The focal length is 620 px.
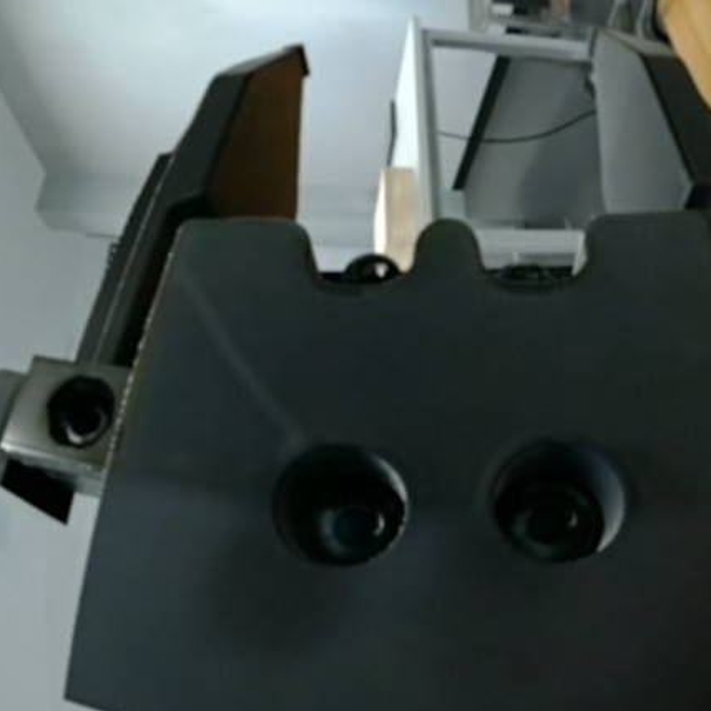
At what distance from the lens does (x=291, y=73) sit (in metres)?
0.098

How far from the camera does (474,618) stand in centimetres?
2.6

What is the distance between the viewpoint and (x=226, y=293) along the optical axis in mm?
37

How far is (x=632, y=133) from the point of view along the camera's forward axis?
76mm

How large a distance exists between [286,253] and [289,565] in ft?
0.062

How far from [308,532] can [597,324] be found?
0.020 metres

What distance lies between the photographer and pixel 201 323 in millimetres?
36

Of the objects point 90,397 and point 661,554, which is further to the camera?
point 90,397

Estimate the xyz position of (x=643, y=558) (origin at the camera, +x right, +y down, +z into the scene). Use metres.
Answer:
(0.013, 0.010, 0.026)

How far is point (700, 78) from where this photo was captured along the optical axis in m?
0.302

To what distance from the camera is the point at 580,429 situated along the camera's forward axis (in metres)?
0.030

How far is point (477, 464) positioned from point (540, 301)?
1.0 centimetres

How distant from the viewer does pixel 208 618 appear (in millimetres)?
27

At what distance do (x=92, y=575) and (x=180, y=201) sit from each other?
0.156ft

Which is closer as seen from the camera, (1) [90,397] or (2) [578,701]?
(2) [578,701]

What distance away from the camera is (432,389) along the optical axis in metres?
0.032

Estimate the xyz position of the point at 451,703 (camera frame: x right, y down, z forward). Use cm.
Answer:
(0.3, 1.5, 2.4)

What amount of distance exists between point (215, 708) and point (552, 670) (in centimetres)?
1.5

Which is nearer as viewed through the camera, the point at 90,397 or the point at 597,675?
the point at 597,675

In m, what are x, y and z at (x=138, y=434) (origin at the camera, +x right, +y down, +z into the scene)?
(-0.012, 0.005, 0.033)
